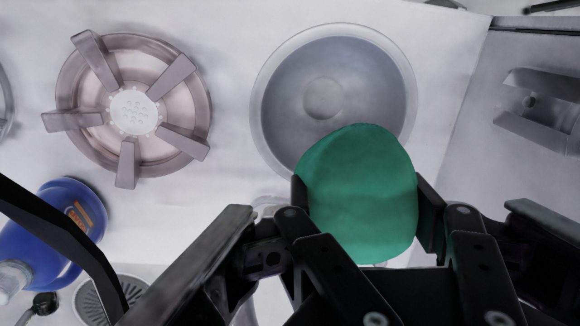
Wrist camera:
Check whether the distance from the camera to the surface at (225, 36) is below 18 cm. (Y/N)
N
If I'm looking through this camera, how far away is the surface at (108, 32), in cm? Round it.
29 cm
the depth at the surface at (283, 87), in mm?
365 mm
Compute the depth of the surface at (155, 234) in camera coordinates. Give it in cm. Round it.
37 cm
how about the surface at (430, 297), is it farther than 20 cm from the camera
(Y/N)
N
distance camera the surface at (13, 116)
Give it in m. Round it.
0.30 m
